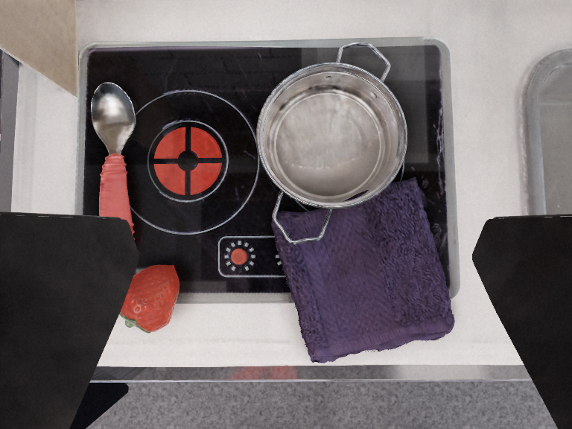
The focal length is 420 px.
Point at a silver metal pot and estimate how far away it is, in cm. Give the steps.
Position in the image: (359, 124)
Opposite edges: (260, 158), (406, 125)
Size in the image = sqrt((406 - 260)^2 + (158 - 125)^2) = 150 px
True size: about 10.0 cm
Distance from the camera = focal length * true size / size in the image = 420 * 10.0 / 150 = 28.0 cm
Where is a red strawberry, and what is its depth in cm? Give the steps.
Position in the image: (159, 297)
Opposite edges: (141, 329), (161, 265)
Size in the image = sqrt((161 - 141)^2 + (329 - 265)^2) = 67 px
True size: about 4.3 cm
Distance from the camera = focal length * true size / size in the image = 420 * 4.3 / 67 = 27.0 cm
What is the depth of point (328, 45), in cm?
31.7
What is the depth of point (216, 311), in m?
0.307
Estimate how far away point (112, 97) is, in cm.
31.1
